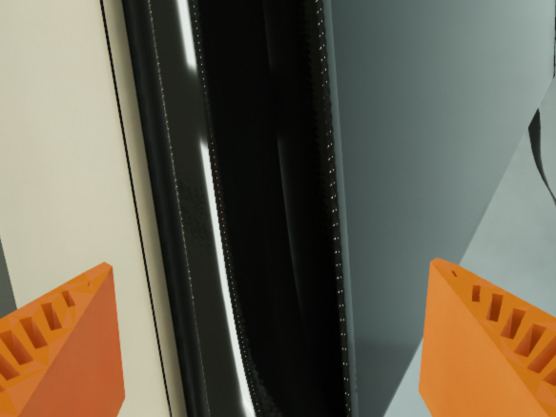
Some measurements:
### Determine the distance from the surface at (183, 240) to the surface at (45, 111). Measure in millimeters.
roughly 46 millimeters

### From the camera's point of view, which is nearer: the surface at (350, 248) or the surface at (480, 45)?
the surface at (350, 248)

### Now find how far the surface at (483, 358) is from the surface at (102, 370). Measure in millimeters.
roughly 54 millimeters

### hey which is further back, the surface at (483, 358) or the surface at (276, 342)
the surface at (276, 342)

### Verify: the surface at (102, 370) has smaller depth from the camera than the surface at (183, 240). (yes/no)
yes

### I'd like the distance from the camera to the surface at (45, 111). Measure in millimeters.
roughly 154 millimeters

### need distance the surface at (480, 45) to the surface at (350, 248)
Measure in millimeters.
roughly 203 millimeters

